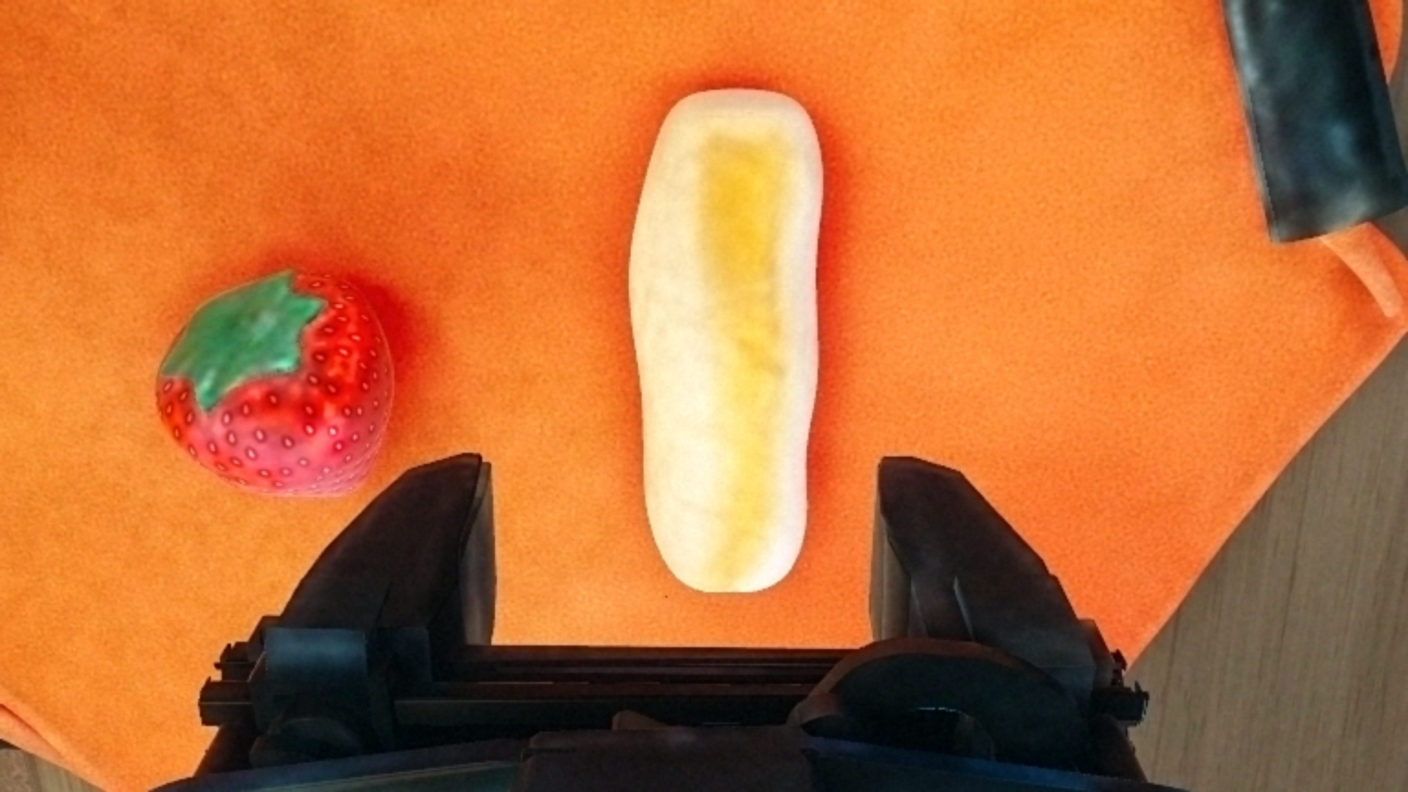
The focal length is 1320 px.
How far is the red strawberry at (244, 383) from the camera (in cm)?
22.2
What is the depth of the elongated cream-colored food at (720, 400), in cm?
24.4
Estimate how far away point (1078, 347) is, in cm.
24.9
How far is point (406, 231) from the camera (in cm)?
24.6
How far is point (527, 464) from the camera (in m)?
0.26
